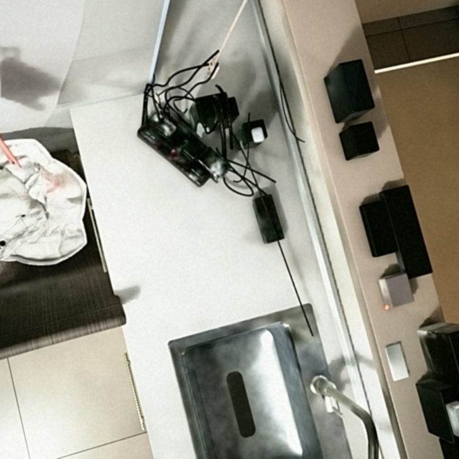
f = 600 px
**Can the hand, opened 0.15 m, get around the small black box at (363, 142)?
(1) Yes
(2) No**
(1) Yes

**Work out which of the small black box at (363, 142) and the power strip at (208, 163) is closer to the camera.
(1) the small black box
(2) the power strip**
(1) the small black box

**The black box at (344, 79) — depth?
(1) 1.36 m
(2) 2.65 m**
(1) 1.36 m

